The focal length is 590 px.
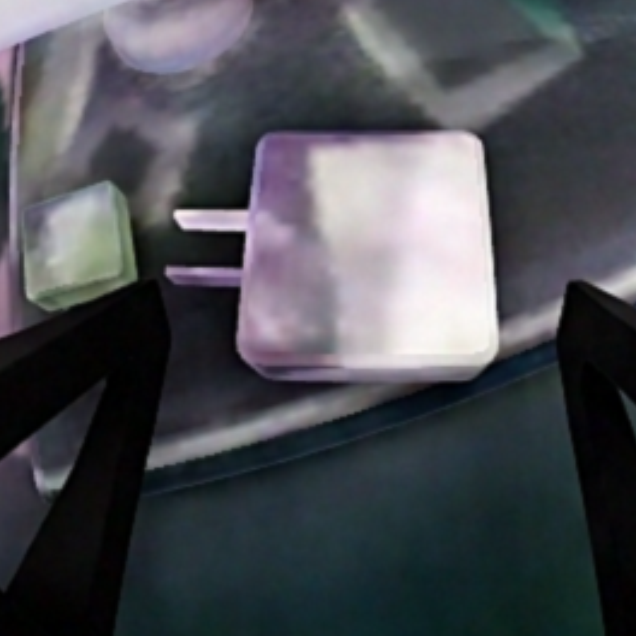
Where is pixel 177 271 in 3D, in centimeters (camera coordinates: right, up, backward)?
(-2.7, 0.8, -11.0)

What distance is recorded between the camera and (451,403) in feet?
0.381

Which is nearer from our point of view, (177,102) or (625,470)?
(625,470)

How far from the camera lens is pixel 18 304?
12.8 cm

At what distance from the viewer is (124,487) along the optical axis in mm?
89

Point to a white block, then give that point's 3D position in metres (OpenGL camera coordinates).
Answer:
(340, 302), at (0.004, 0.003, -0.101)

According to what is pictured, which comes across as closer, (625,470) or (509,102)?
(625,470)

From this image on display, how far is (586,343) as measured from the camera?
84mm

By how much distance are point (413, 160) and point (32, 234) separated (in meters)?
0.085

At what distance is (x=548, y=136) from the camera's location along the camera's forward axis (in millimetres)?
125

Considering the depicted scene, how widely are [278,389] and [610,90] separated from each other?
0.108 metres

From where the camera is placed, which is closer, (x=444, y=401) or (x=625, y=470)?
(x=625, y=470)

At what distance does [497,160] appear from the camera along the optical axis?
12.5cm

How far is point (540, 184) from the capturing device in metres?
0.122

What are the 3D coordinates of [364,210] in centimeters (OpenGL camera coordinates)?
(0.9, 2.0, -10.5)

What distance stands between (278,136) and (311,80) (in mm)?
34

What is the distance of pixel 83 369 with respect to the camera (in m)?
0.076

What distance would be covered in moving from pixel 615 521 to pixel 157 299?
8.2 cm
